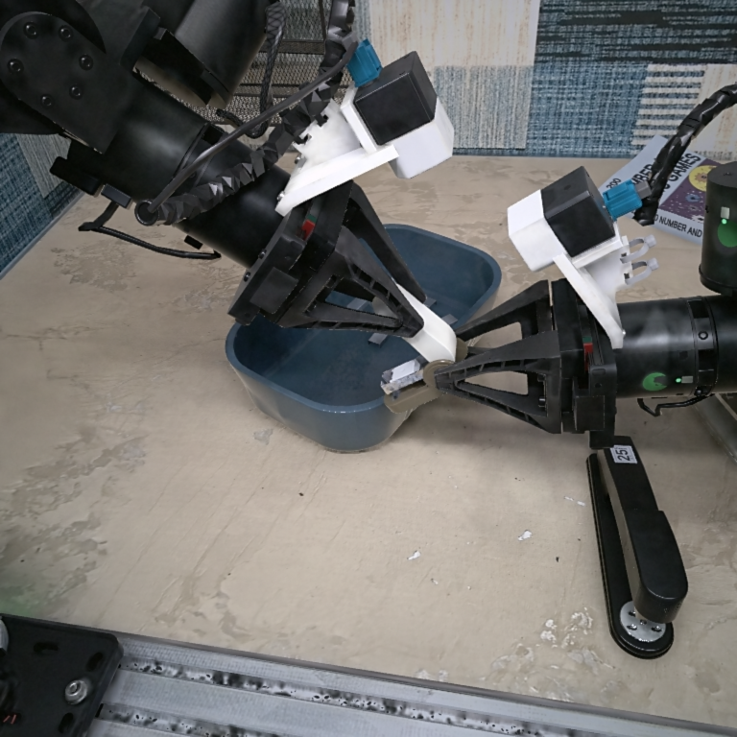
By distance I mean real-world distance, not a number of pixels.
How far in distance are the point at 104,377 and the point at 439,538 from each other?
13.86 inches

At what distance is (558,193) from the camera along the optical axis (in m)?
0.33

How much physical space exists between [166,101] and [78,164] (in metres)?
0.05

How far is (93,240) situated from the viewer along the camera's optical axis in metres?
0.80

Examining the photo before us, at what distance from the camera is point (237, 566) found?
0.46 metres

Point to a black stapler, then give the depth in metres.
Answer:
(619, 503), 0.430 metres

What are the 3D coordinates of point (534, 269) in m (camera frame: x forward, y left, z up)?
(0.343, -0.087, 0.052)

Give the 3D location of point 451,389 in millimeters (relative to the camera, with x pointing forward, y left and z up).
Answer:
(408, -52, -13)

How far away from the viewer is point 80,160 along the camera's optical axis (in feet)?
1.06

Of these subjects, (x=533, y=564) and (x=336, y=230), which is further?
(x=533, y=564)

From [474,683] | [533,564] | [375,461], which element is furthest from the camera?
[375,461]

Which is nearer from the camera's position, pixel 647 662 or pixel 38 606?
pixel 647 662

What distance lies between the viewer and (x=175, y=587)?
456 mm

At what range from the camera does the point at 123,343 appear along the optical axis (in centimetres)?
65.2

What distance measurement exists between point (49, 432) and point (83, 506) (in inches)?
3.79

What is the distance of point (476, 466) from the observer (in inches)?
20.20

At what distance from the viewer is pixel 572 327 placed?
36.8 centimetres

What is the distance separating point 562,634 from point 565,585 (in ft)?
0.11

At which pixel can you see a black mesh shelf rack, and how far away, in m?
(309,46), 0.782 m
